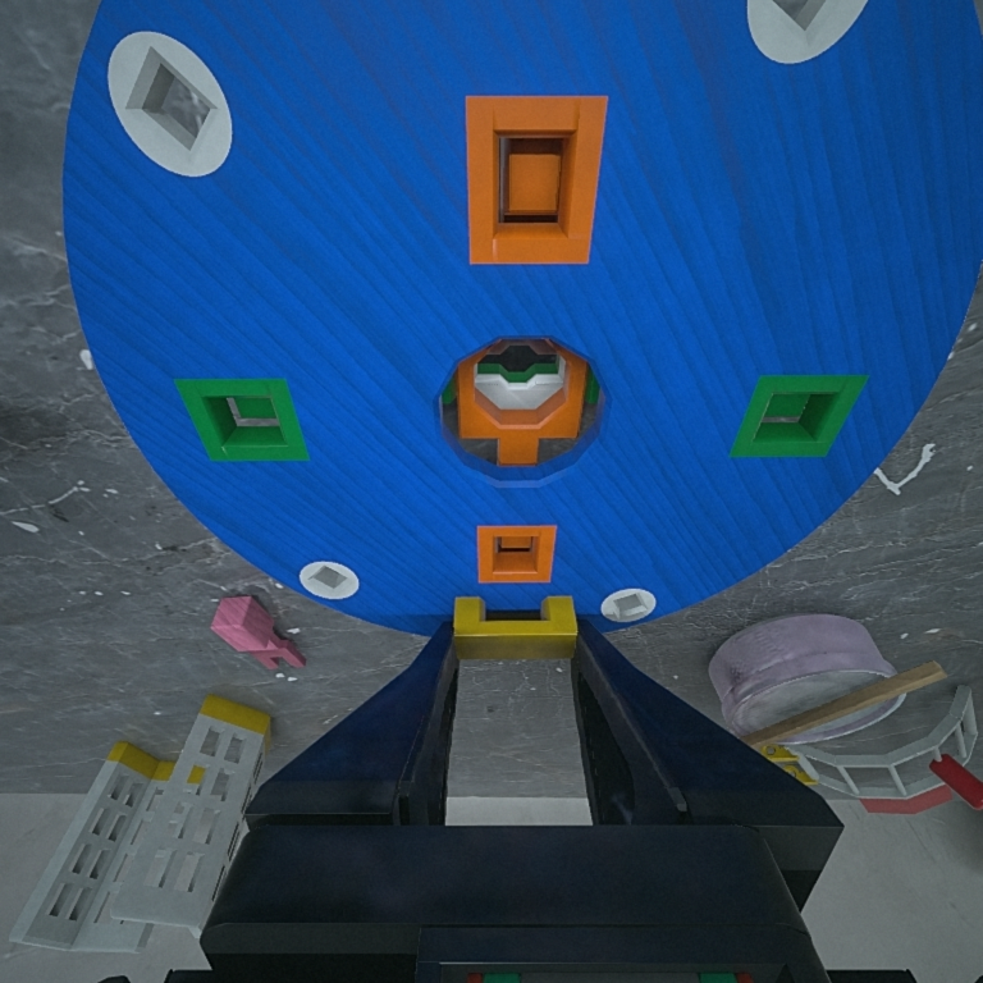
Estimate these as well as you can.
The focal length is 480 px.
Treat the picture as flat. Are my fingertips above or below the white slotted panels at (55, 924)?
Above

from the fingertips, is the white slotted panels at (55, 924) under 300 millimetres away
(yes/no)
No

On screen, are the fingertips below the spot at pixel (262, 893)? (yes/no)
No

